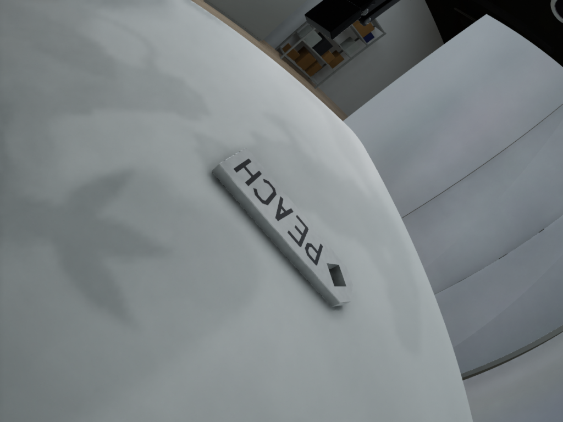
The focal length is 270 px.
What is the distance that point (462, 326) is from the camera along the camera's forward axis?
0.847 m

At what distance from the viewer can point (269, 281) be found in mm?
95

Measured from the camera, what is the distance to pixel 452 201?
107.8 centimetres

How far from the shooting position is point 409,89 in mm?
1395

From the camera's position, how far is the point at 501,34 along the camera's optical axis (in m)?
0.987

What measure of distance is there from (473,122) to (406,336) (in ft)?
4.451

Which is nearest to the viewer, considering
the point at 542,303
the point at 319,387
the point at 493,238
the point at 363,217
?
the point at 319,387

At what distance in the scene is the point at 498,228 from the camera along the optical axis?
899 millimetres

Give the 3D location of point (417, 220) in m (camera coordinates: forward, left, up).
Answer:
(1.184, -0.638, -0.045)

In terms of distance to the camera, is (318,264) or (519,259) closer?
(318,264)

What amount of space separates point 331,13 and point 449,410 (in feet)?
0.975

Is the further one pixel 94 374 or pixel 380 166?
pixel 380 166

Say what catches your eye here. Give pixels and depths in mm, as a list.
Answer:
- name tag (250, 191): 105 mm

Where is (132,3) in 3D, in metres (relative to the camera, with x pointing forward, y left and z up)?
(0.122, 0.096, 0.134)

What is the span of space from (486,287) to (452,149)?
66.6 centimetres

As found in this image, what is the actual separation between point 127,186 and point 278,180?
0.269ft

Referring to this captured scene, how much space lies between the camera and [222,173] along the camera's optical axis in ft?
0.329

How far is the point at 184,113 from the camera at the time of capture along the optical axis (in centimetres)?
10.8
